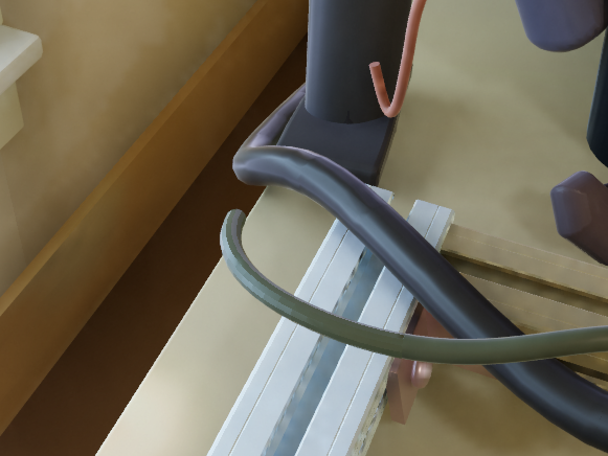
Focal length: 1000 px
Q: Report the point-to-point distance between point [32, 410] and point [500, 179]. Use cm. Number only.
A: 93.1
Q: What's the distance from my viewpoint to point [108, 259] (cm)? Number only.
A: 134.1
Q: which is deeper point [500, 179] or point [231, 405]
A: point [500, 179]
Q: Now find how far point [182, 406] is from point [115, 162]. Use cm. Number only.
A: 97.9
Q: From point [108, 259], how far is point [231, 405] (cm)? Number only.
A: 100.8
Q: What's the range from the camera to point [182, 406] (cm)? Number only.
A: 36.0
Q: What's the distance from my viewpoint to point [401, 164] (cm)? Number only.
A: 45.3
Q: What depth does the camera see point [32, 410] at (cm)? Number only.
A: 124.3
